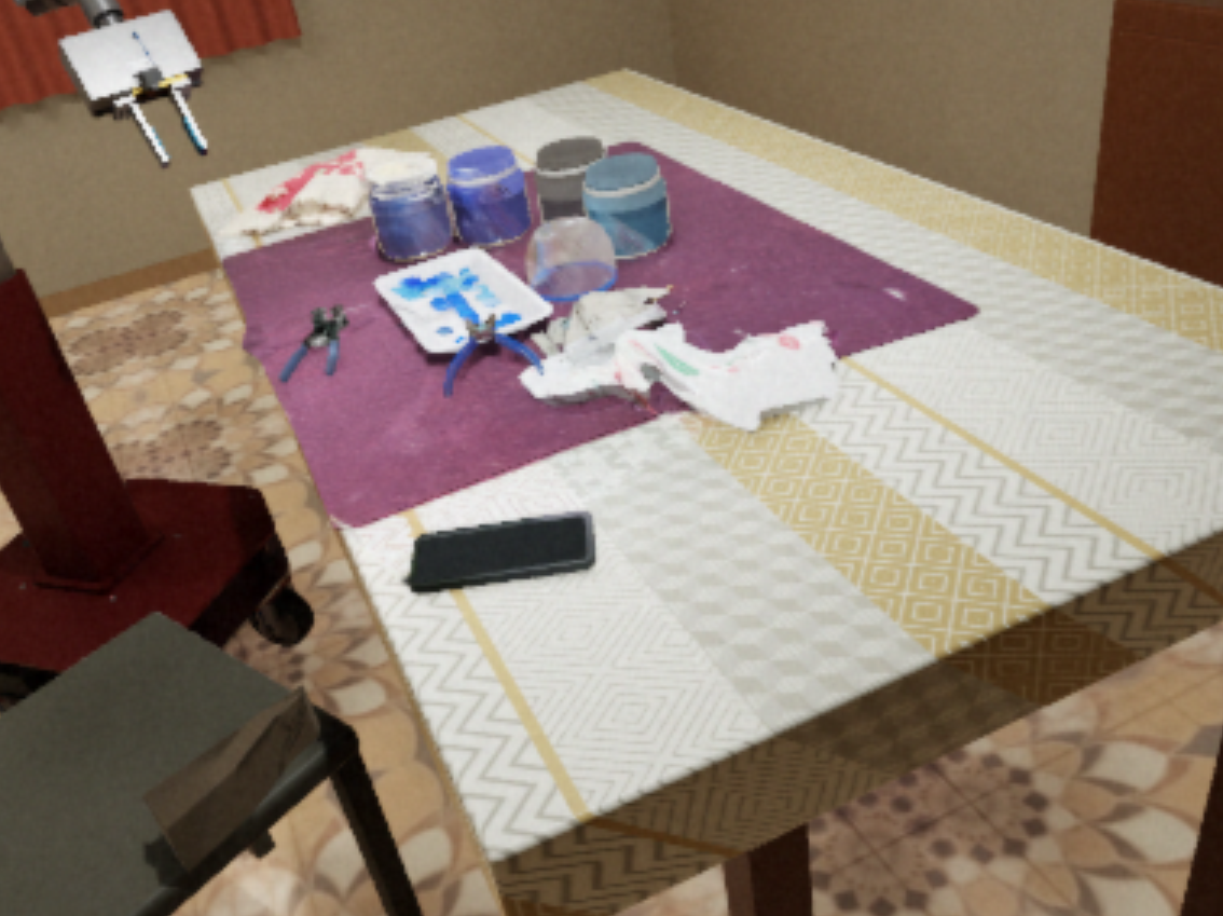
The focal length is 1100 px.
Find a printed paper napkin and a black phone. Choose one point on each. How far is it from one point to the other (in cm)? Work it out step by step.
Printed paper napkin: pixel (758, 373), depth ≈ 111.2 cm
Black phone: pixel (528, 551), depth ≈ 93.1 cm
Difference across the image ≈ 28.1 cm
Depth difference = 111.2 - 93.1 = 18.1 cm
Straight-line distance = √(difference across the image² + depth difference²) = √(28.1² + 18.1²) = 33.4 cm
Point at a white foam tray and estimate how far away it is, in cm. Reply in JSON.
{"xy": [509, 296], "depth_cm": 138.3}
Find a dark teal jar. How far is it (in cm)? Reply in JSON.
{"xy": [642, 199], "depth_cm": 139.9}
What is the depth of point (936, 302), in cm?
120.8
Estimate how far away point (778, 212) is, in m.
1.50
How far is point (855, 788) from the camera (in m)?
0.80
